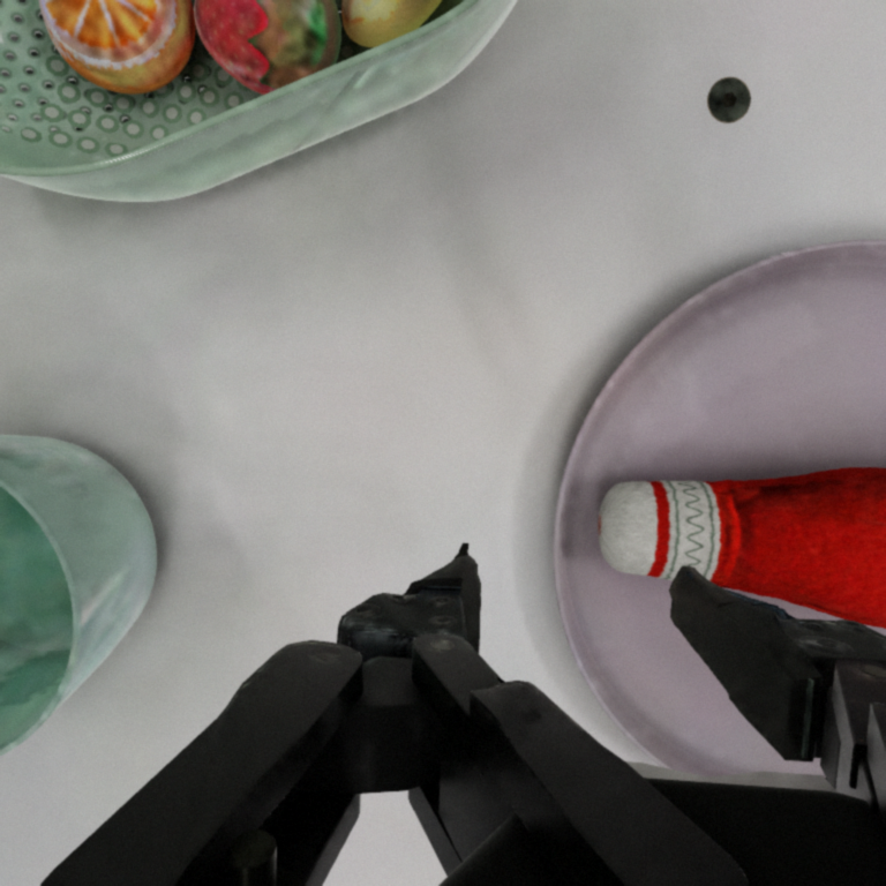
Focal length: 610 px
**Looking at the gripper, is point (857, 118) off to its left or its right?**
Right

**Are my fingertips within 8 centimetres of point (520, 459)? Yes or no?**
No

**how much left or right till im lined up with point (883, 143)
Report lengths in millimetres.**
Right 155 millimetres

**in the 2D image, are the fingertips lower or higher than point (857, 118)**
Lower

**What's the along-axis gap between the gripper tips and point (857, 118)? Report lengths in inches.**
About 4.4 inches

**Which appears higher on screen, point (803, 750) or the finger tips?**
The finger tips

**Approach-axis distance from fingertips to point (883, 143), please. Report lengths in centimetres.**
About 11.4 centimetres

